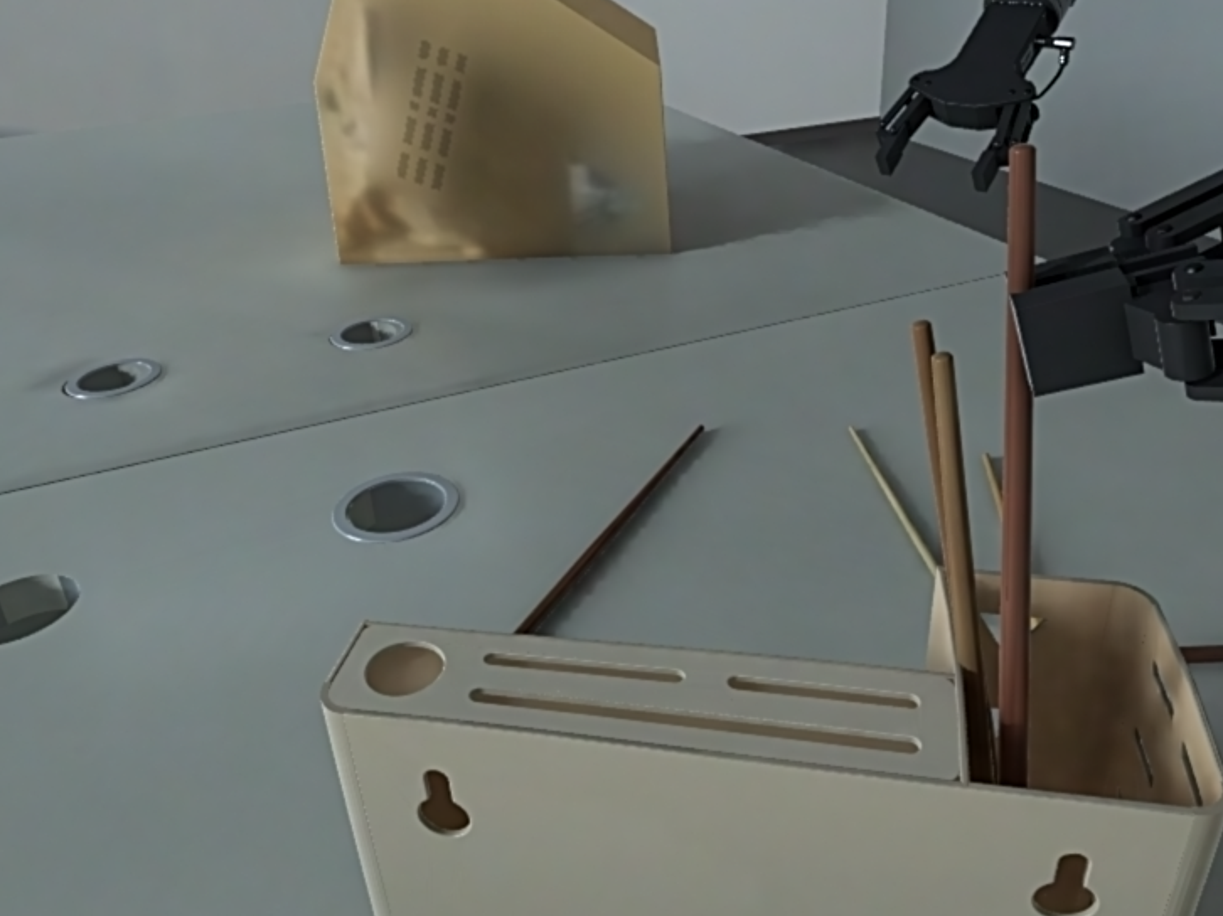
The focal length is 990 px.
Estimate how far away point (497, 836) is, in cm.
24.3
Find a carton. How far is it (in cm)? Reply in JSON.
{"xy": [443, 64], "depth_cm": 90.1}
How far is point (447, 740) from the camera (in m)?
0.230
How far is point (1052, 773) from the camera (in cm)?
30.1
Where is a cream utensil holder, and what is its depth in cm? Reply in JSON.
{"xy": [558, 881], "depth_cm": 24.7}
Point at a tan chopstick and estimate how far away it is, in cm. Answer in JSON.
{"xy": [957, 505], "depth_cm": 22.0}
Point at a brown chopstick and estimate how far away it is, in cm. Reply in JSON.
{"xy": [1020, 447], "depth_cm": 19.6}
